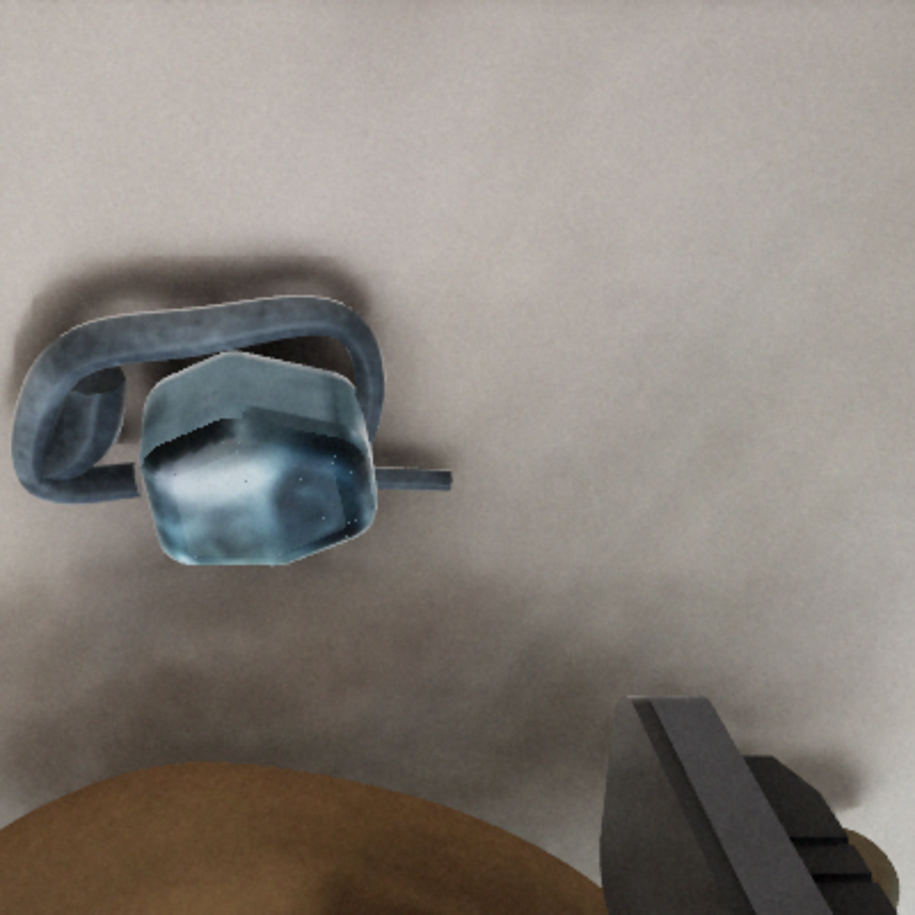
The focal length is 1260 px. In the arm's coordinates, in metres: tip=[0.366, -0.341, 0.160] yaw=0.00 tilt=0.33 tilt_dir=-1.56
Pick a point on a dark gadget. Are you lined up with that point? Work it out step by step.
Dark gadget: at (266, 426)
Spot straight below the gripper: (255, 251)
Error right in the image ~ 0.002 m
Error up in the image ~ -0.016 m
Image right, in the arm's axes = (cos(yaw), sin(yaw)) = (cos(0.00), sin(0.00)) = (1.000, 0.000)
Image up, in the arm's axes = (-sin(yaw), cos(yaw)) = (0.000, 1.000)
Move = error right * image right + error up * image up = 0.002 * (1.000, 0.000) + (-0.016) * (0.000, 1.000) = (0.002, -0.016) m
New position = tip + move = (0.366, -0.341) + (0.002, -0.016) = (0.368, -0.357) m
Length of the move = sqrt(0.002**2 + (-0.016)**2) = 0.016 m
Lined up (within 0.02 m)? 0.016 < 0.02, so yes
